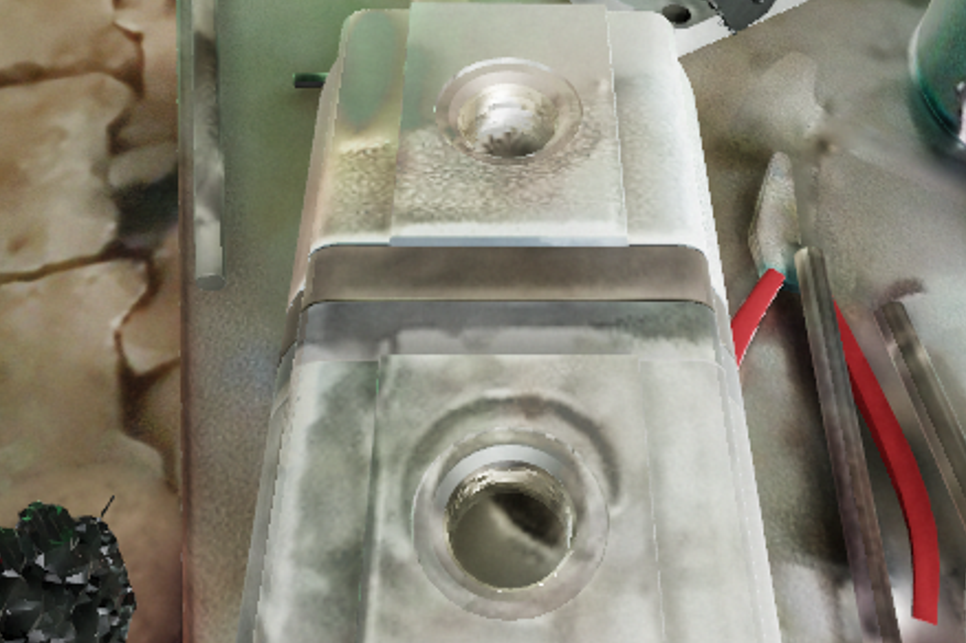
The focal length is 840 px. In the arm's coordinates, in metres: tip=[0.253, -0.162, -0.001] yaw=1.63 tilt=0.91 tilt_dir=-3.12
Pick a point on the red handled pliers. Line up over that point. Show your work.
Red handled pliers: at (923, 604)
Spot straight below the gripper: (522, 629)
Error right in the picture: about 0.104 m
Error up in the picture: about 0.023 m
Picture right, in the arm's axes = (cos(yaw), sin(yaw)) = (cos(1.63), sin(1.63)) = (-0.059, 0.998)
Picture up, in the arm's axes = (-sin(yaw), cos(yaw)) = (-0.998, -0.059)
Move = error right * picture right + error up * picture up = 0.104 * (-0.059, 0.998) + 0.023 * (-0.998, -0.059) = (-0.029, 0.102) m
New position = tip + move = (0.253, -0.162) + (-0.029, 0.102) = (0.224, -0.060) m
Length of the move = sqrt((-0.029)^2 + 0.102^2) = 0.106 m
Lined up already (within 0.02 m)? 0.106 >= 0.02, so no
